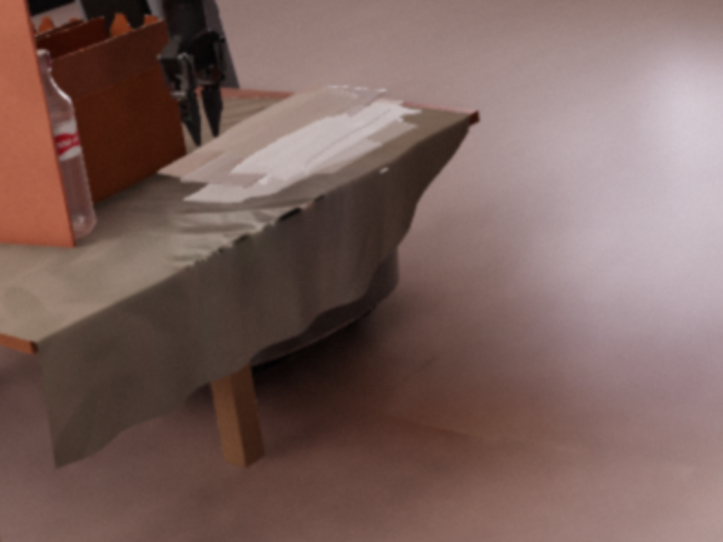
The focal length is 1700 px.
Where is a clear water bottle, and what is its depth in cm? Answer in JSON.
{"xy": [77, 181], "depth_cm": 197.2}
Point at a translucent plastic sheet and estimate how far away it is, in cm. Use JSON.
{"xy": [221, 174], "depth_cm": 209.8}
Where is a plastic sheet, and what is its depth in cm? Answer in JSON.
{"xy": [302, 115], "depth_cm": 225.1}
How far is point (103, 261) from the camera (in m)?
1.918
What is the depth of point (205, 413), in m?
2.700
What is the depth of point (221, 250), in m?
1.909
